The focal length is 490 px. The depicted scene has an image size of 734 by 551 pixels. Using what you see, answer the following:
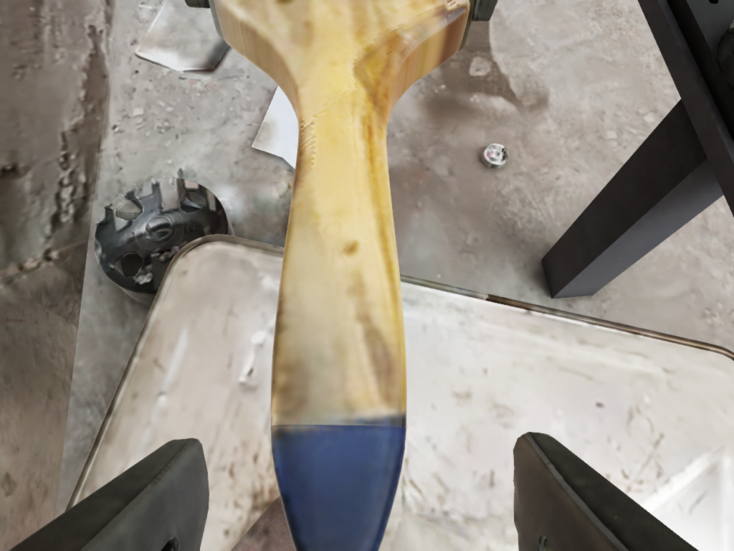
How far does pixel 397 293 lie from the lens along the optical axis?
8.6 centimetres

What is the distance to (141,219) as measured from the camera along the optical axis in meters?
0.449

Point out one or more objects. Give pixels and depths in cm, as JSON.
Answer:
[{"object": "yellow handled paint brush", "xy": [349, 252], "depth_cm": 8.7}, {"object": "bottle cap", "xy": [494, 151], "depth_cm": 53.8}]

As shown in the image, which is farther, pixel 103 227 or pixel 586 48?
pixel 586 48

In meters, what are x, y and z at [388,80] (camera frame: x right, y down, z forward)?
(0.005, -0.042, 0.106)

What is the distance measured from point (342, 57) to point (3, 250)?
36.3 centimetres

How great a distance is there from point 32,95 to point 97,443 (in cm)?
37.2

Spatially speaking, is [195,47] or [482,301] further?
[195,47]

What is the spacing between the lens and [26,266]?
1.266 ft

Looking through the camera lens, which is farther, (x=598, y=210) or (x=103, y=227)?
(x=103, y=227)

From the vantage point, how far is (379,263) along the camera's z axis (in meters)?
0.087

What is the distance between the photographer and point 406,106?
0.570 m

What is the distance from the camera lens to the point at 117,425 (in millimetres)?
178

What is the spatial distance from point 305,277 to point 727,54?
0.264m

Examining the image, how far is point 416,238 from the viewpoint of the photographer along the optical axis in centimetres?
50.4

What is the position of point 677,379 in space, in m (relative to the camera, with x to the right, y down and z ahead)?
(0.121, 0.040, 0.192)

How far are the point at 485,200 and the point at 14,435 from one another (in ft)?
1.503

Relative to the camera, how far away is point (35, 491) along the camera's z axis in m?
0.372
